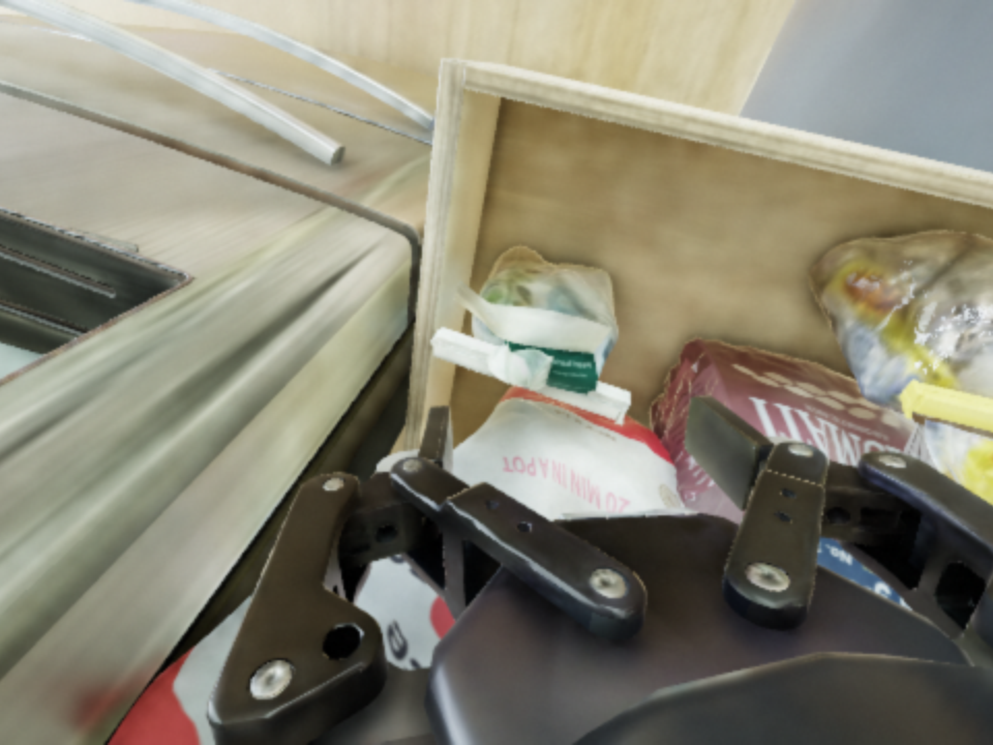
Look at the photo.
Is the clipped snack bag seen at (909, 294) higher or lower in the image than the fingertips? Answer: higher
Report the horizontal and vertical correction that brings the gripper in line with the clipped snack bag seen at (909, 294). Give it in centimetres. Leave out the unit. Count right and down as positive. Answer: [18.0, -3.4]
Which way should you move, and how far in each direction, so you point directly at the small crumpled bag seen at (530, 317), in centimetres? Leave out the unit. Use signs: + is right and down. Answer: [-0.8, -2.7]
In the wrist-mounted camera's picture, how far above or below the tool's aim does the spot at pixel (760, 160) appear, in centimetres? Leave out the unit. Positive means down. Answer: -9.8
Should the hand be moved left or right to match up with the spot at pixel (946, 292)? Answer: right
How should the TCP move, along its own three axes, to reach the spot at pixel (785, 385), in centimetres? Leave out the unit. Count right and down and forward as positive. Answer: [14.4, 2.1, 7.5]
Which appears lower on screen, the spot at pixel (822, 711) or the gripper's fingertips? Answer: the spot at pixel (822, 711)
